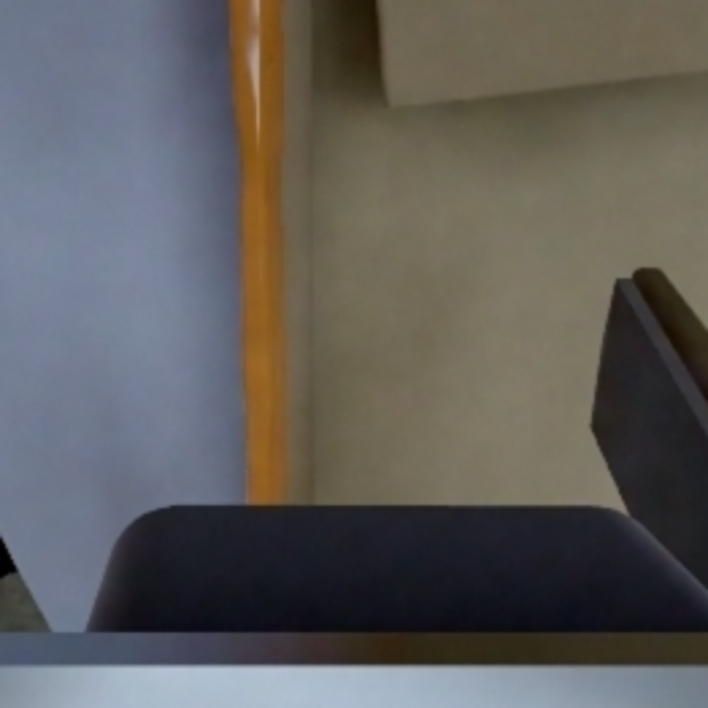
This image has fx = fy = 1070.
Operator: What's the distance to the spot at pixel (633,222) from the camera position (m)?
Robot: It's roughly 0.200 m from the lens.
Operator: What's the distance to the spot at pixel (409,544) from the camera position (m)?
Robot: It's roughly 0.044 m from the lens.
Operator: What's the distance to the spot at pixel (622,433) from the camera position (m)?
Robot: It's roughly 0.143 m from the lens.
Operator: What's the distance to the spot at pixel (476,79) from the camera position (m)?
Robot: It's roughly 0.157 m from the lens.
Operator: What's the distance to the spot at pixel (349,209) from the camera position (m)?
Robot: It's roughly 0.194 m from the lens.
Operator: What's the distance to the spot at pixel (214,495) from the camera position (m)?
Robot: It's roughly 0.238 m from the lens.
